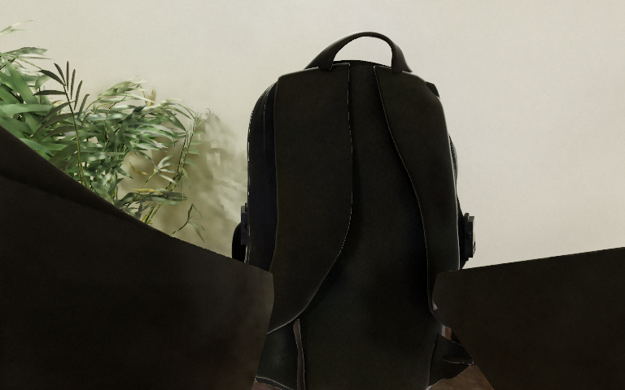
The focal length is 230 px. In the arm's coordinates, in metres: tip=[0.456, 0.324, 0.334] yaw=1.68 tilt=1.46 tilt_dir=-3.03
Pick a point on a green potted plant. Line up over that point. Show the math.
Green potted plant: at (108, 155)
Where the gripper would land: below the picture
Offset right in the picture ≈ -0.267 m
Offset up in the picture ≈ 0.215 m
Picture right, in the arm's axes = (cos(yaw), sin(yaw)) = (cos(1.68), sin(1.68)) = (-0.109, 0.994)
Picture up, in the arm's axes = (-sin(yaw), cos(yaw)) = (-0.994, -0.109)
Move = offset right · picture right + offset up · picture up = -0.267 · (-0.109, 0.994) + 0.215 · (-0.994, -0.109) = (-0.185, -0.289) m
New position = tip + move = (0.456, 0.324) + (-0.185, -0.289) = (0.271, 0.035) m
Length of the move = √((-0.185)² + (-0.289)²) = 0.343 m
Already lined up (within 0.02 m)? 0.343 ≥ 0.02, so no
